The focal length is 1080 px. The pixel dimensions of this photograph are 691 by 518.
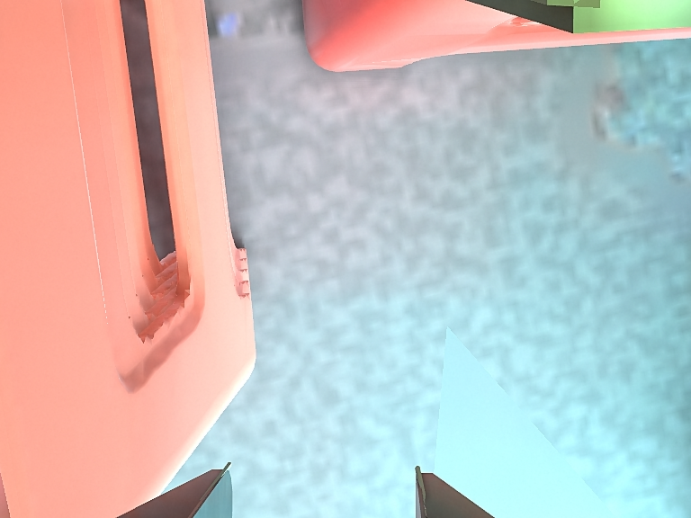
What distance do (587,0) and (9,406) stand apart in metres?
0.196

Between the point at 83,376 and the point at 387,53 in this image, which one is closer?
the point at 83,376

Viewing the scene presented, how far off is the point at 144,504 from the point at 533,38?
484mm

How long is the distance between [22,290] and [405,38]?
0.984 feet

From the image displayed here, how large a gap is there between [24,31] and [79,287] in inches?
2.65

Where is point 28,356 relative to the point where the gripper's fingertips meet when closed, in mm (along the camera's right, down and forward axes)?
(-69, -2, 133)

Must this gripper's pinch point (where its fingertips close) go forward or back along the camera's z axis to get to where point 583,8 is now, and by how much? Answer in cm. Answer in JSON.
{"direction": "back", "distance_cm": 4.7}

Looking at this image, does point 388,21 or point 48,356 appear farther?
point 388,21

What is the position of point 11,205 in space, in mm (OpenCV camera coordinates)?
(-75, -12, 244)

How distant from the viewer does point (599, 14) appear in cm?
6.8

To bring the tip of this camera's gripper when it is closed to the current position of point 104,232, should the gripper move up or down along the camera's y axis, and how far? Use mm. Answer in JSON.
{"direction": "up", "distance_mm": 32}

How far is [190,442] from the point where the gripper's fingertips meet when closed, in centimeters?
29.4

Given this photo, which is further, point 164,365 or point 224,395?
point 224,395

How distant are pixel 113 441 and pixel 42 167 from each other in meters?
0.085

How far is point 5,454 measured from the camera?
236 millimetres

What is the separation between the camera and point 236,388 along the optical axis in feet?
1.642

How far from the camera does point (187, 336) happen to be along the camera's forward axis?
0.404 m

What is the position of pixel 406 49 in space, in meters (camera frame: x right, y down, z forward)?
(0.031, -0.106, 0.548)

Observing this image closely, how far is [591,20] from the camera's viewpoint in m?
0.068

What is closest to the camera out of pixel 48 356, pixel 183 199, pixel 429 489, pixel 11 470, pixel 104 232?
pixel 429 489

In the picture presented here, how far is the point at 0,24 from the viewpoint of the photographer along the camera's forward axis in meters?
0.245

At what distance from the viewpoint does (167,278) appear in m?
0.448

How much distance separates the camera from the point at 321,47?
0.595 m

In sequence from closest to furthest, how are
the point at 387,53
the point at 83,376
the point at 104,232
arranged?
the point at 83,376
the point at 104,232
the point at 387,53

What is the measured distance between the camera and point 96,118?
1.050 ft

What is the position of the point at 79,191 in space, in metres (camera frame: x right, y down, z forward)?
(-0.071, -0.018, 0.291)

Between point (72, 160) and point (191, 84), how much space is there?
0.523 ft
